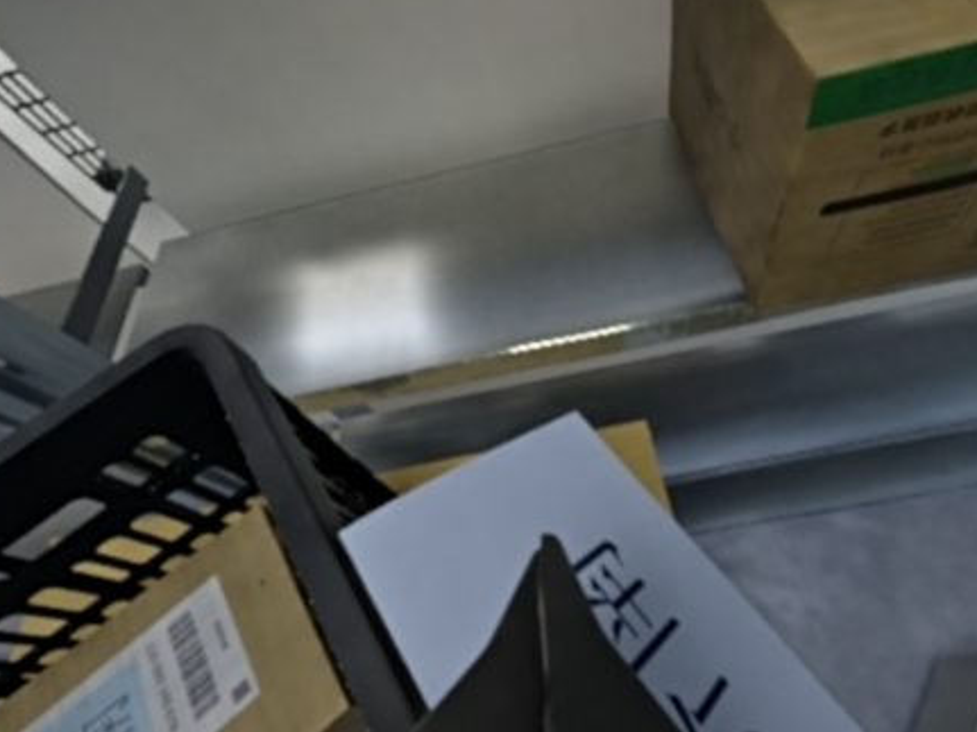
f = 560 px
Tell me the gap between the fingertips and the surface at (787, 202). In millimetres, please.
239 mm, roughly.
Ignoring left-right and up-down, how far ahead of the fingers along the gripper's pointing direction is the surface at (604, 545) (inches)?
That'd be 4.0 in.
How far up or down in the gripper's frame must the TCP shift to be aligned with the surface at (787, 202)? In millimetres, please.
Go 40 mm up.
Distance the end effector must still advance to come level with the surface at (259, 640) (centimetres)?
About 14.1 cm.
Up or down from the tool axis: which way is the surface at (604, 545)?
Move the gripper down.
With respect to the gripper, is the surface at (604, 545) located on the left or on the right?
I'm going with right.
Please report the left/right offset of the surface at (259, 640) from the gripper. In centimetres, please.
I'd say 15.9 cm to the left.
